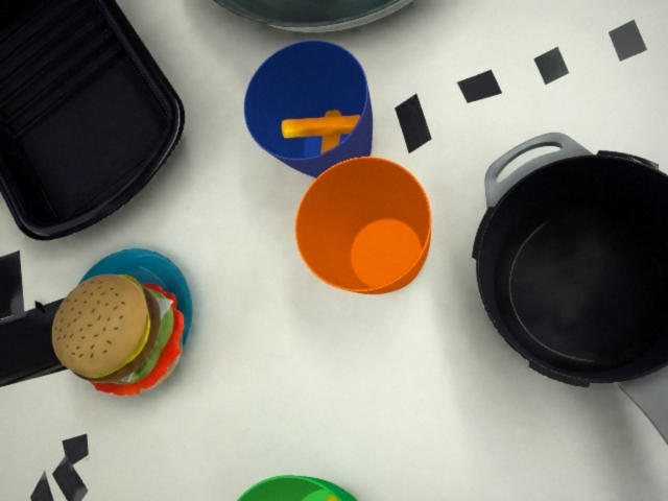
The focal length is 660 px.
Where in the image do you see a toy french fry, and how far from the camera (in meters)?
[319, 129], 0.441 meters

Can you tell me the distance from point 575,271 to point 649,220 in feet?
0.169

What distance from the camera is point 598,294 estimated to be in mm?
401

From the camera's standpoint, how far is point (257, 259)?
0.467m

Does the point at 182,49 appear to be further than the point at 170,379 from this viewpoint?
Yes

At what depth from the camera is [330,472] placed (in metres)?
0.420

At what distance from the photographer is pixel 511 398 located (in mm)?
403

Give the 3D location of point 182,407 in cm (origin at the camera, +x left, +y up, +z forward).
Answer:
(10.5, -10.8, 45.5)

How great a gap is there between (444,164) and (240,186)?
14.8 centimetres

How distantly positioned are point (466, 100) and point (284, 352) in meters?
0.212

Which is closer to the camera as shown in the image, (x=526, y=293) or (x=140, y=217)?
(x=526, y=293)

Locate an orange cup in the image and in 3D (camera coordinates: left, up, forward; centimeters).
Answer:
(352, 239), at (-1.2, 0.7, 44.7)

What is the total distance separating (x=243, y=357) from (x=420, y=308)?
4.92 inches

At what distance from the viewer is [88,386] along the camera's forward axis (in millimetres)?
477

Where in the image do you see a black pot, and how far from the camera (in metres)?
(572, 308), 0.403 metres

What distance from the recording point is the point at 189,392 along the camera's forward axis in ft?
1.498

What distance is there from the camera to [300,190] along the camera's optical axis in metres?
0.471

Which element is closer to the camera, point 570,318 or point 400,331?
point 570,318

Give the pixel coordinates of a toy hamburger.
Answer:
(119, 328)

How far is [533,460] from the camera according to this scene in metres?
0.392

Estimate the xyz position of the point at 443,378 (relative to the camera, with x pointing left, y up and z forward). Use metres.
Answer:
(-0.069, -0.080, 0.416)
